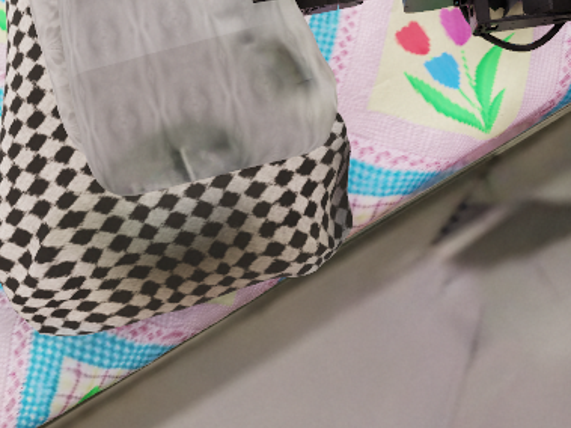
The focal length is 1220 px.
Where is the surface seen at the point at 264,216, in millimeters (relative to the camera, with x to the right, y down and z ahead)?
(-21, 2, 1201)

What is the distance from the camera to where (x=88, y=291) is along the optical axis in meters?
1.20

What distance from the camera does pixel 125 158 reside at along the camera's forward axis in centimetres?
102.2

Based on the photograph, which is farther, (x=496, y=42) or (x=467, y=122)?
(x=467, y=122)

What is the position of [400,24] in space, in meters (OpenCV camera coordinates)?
(0.125, -0.206, 1.313)

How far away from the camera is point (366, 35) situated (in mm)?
1312

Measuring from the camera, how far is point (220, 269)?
121.5 cm

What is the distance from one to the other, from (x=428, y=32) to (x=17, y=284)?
1.669 feet

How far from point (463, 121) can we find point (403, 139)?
0.225 feet

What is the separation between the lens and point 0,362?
1.28 meters

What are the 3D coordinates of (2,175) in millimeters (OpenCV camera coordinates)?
(-273, -37, 1181)

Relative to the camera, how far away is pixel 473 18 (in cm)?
101.5

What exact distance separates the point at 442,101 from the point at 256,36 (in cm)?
35.3

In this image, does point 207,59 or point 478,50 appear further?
point 478,50

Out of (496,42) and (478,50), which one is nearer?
(496,42)

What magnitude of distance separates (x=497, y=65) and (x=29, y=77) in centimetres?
50.0

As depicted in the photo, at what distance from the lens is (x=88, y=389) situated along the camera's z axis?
1275 millimetres

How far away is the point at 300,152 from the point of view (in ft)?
3.51

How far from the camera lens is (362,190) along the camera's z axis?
129.4 cm

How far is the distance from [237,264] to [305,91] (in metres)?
0.24

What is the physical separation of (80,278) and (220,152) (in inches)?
9.31
